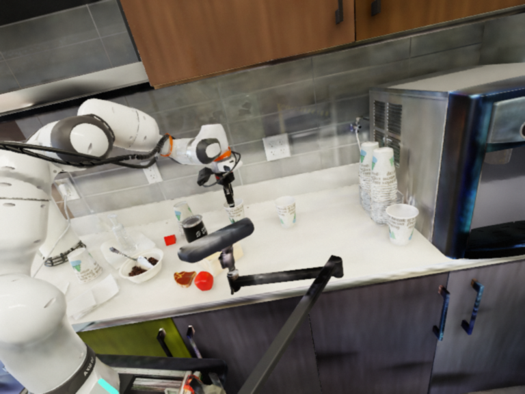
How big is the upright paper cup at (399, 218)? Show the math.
Actual span ≈ 13.4 cm
Opposite edges: (393, 243), (404, 204)
Span in the image = sqrt((404 - 393)^2 + (243 - 204)^2) = 41 px
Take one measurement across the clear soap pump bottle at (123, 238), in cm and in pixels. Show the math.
Actual span ≈ 10.5 cm
Opposite edges: (120, 231), (130, 252)
Span in the image = sqrt((130 - 120)^2 + (252 - 231)^2) = 23 px
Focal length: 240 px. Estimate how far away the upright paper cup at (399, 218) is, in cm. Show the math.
Distance from the camera = focal length * actual span / span in the image = 240 * 13.4 / 41 = 78.4 cm
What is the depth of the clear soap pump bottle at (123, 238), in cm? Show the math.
Distance from the camera = focal length * actual span / span in the image = 240 * 10.5 / 23 = 109.6 cm
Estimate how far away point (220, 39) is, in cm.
67.1
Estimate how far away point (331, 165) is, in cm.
120.7
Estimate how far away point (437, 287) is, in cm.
75.5
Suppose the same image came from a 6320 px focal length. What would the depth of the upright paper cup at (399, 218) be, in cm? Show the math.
Distance from the camera = focal length * actual span / span in the image = 6320 * 13.4 / 41 = 2065.6 cm
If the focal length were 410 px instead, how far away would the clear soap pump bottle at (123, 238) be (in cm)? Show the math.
Distance from the camera = focal length * actual span / span in the image = 410 * 10.5 / 23 = 187.2 cm
